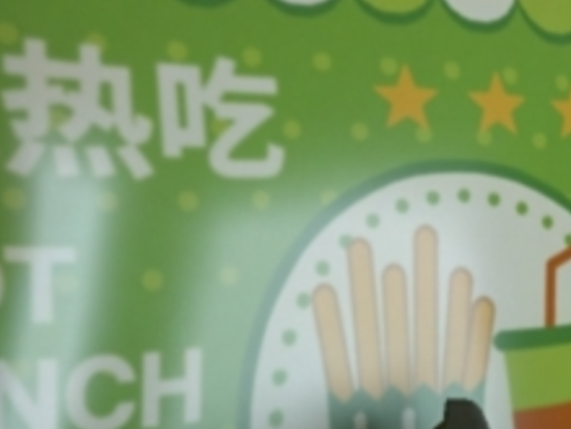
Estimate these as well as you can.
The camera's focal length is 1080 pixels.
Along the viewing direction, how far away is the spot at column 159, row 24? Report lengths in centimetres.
Around 11.6 cm.
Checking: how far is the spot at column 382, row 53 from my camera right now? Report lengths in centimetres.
It's about 12.4 cm away.
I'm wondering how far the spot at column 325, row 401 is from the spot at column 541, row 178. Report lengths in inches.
Just about 1.5 in.
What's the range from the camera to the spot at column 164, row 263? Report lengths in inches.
4.4 in.
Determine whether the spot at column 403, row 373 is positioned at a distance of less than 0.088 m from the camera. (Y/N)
N
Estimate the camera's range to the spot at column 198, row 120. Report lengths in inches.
Roughly 4.5 in.
